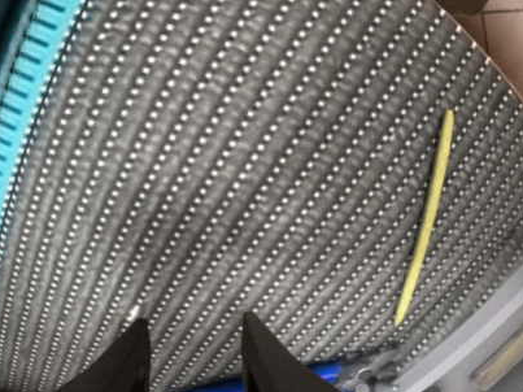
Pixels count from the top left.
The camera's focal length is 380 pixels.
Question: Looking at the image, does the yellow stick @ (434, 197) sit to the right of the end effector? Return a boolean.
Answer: true

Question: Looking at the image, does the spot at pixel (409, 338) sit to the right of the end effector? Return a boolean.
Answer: true

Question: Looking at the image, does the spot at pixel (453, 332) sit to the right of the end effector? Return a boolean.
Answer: true

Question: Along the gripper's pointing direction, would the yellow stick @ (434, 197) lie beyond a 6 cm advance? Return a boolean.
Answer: false

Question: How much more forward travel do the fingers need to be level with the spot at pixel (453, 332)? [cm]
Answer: Roughly 2.5 cm.

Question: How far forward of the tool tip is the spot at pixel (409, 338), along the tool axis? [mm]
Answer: 41 mm along the approach axis.

